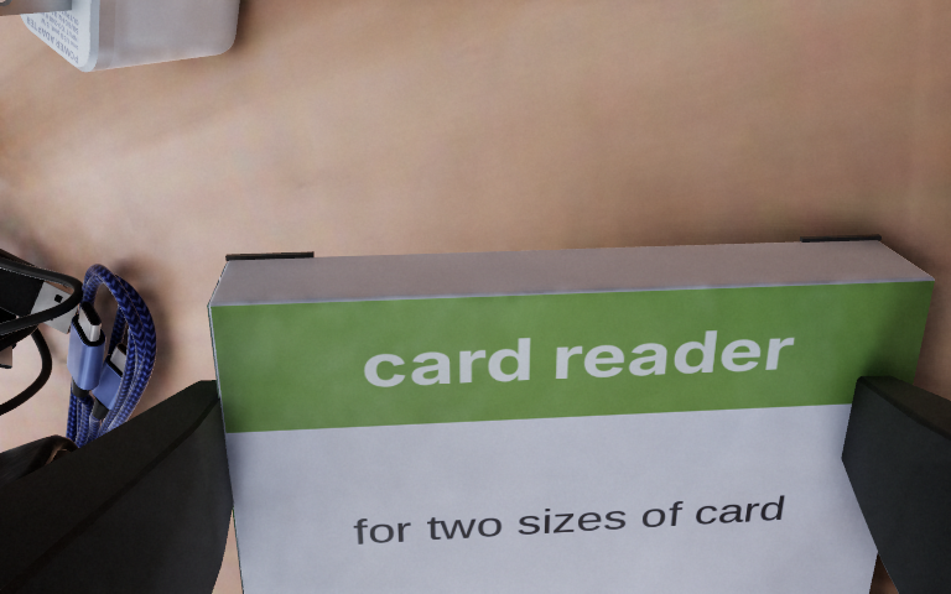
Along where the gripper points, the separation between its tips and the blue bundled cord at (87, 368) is 12.8 cm.
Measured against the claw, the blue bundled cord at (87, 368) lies left.
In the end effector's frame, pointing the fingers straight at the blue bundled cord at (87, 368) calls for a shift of 11.1 cm to the left and 5.7 cm down.
